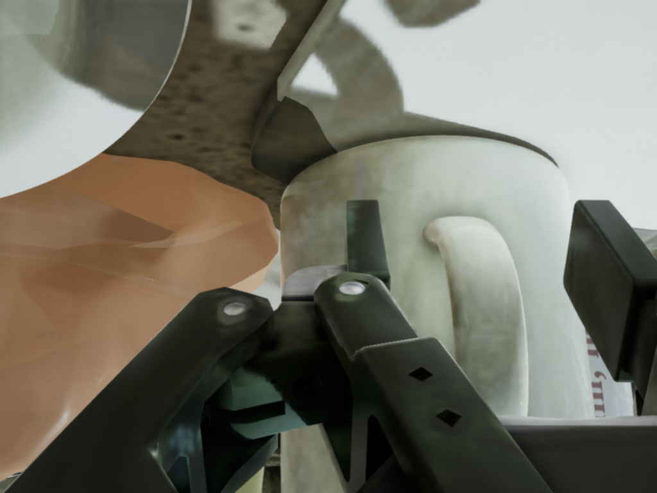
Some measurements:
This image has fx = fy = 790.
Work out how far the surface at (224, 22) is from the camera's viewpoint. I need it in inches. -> I'd say 7.3 inches.
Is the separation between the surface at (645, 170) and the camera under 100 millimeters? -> Nope.
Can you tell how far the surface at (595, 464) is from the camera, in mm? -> The camera is 93 millimeters from the surface at (595, 464).
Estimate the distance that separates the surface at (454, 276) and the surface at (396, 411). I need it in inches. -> About 3.3 inches, straight-line.
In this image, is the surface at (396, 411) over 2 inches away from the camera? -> Yep.
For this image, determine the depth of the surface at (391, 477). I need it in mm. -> 91 millimeters or so.
